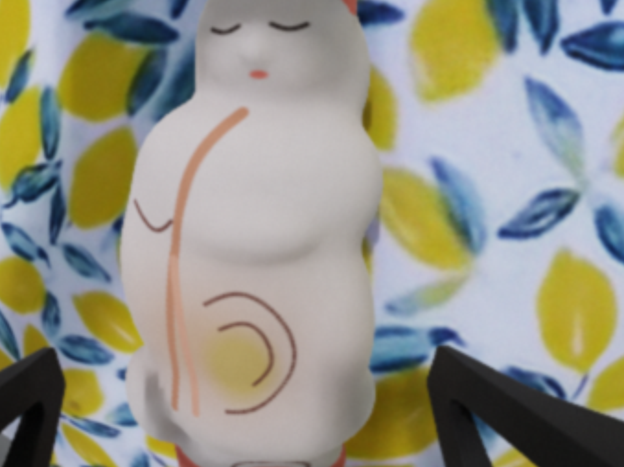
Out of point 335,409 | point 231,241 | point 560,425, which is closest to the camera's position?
point 560,425

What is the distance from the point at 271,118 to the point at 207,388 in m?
0.092

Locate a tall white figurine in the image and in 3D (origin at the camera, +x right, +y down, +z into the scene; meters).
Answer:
(247, 181), at (-0.018, -0.015, 0.121)

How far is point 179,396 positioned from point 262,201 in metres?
0.080

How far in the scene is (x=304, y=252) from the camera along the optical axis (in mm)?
127

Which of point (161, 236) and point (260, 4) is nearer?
point (260, 4)

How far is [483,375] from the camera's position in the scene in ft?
0.293

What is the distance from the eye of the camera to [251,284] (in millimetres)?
128

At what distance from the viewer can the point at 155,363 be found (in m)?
0.156

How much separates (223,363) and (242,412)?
2.0 cm

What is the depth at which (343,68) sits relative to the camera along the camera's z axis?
12.6cm

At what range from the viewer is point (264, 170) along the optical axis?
0.120 metres

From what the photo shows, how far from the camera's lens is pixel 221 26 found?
0.113m

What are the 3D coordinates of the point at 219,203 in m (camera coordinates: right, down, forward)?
(-0.026, -0.009, 0.122)

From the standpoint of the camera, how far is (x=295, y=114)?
4.89 inches

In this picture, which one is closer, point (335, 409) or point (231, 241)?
point (231, 241)

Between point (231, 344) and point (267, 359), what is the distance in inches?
0.49

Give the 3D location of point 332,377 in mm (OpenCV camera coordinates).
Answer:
(7, 47, 138)
